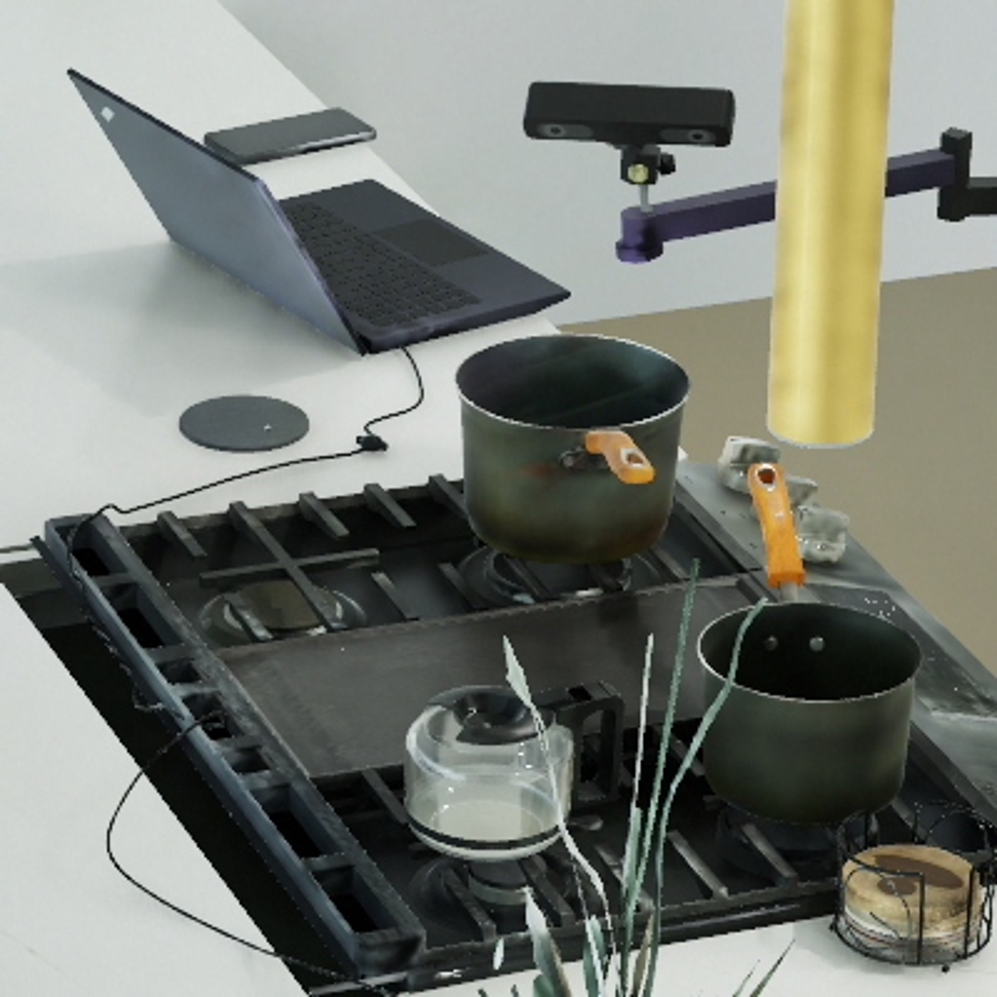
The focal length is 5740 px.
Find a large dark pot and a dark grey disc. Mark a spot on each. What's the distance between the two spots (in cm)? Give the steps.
Large dark pot: at (577, 492), depth ≈ 460.4 cm
Dark grey disc: at (240, 427), depth ≈ 491.7 cm
Offset in the image plane ≈ 30.6 cm
Depth offset = 491.7 - 460.4 = 31.3 cm
Total distance = √(offset in the image plane² + depth offset²) = √(30.6² + 31.3²) = 43.8 cm
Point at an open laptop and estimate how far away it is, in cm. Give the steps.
Pixel: (380, 250)
Edges: (87, 107), (475, 328)
Size in pixels = √((475 - 87)² + (328 - 107)²) = 447 px
Real size ≈ 40.9 cm
Depth = focal length × real size / size in pixels = 5740 × 40.9 / 447 = 525.2 cm
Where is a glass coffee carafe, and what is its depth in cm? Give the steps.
Pixel: (447, 761)
Edges: (404, 776), (620, 768)
Size in pixels = √((620 - 404)² + (776 - 768)²) = 216 px
Real size ≈ 16.6 cm
Depth = focal length × real size / size in pixels = 5740 × 16.6 / 216 = 441.1 cm
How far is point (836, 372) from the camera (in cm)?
328.7
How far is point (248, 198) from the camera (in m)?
4.994
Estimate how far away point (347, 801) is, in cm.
429.5
